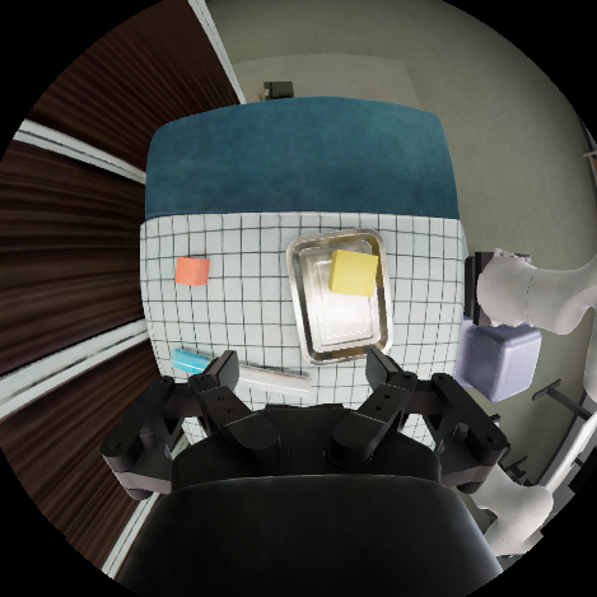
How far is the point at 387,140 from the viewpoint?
382mm

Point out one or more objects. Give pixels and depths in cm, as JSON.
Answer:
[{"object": "red-orange block", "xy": [189, 267], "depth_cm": 39.1}, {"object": "yellow block", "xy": [358, 278], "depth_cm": 35.9}]

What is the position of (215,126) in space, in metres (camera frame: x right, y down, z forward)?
(-0.184, -0.380, 0.388)

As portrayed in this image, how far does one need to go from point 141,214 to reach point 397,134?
2.295 ft

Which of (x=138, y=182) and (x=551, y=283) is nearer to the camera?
(x=551, y=283)

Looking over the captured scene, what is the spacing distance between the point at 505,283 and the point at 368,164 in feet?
1.202

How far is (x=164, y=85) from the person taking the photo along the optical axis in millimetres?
420

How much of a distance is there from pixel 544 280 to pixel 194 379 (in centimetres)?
49.2

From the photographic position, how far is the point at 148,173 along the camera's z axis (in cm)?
40.7

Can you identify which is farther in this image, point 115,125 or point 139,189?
point 139,189

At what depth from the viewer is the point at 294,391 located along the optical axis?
0.425 m

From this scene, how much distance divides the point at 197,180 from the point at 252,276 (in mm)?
243

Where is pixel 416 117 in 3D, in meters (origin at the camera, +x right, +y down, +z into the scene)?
(0.268, -0.419, 0.366)

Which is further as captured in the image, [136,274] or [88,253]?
[136,274]

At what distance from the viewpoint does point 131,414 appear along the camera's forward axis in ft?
0.212

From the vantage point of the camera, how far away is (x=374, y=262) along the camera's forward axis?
1.161ft

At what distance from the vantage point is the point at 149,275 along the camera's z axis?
1.444 ft

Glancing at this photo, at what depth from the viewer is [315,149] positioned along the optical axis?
39.3cm
